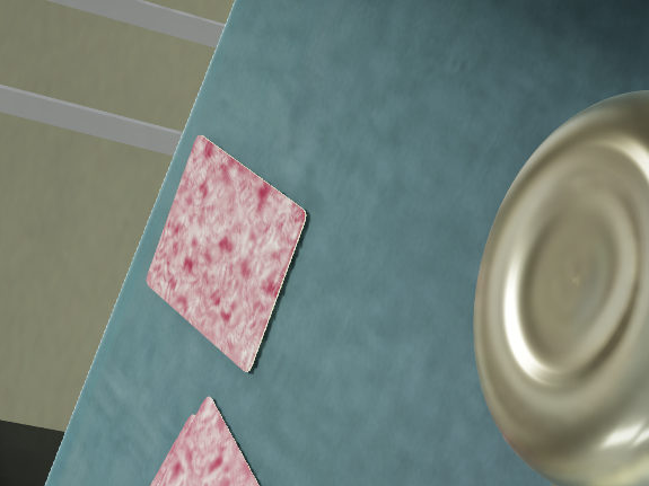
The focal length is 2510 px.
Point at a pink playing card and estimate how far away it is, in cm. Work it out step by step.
Location: (217, 254)
Opposite edges: (196, 327), (253, 172)
Size in pixels = √((253 - 196)² + (327 - 172)²) = 165 px
True size ≈ 5.6 cm
Depth = focal length × true size / size in pixels = 2510 × 5.6 / 165 = 85.2 cm
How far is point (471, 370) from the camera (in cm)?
70.8
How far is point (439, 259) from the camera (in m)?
0.732
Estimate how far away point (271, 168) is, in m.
0.824
